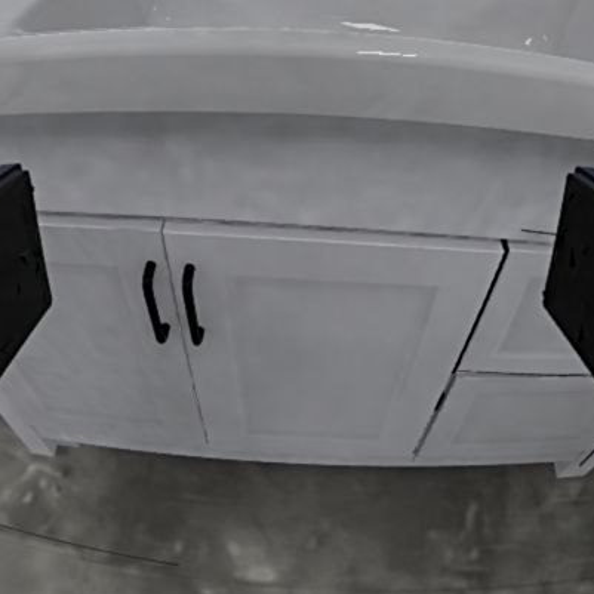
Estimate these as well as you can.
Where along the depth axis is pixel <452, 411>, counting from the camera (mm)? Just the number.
667
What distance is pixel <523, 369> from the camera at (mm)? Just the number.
597
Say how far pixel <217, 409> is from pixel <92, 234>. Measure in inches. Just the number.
11.9
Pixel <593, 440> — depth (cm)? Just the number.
75.0
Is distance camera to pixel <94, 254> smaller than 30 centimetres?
No
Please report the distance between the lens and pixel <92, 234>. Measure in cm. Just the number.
45.4
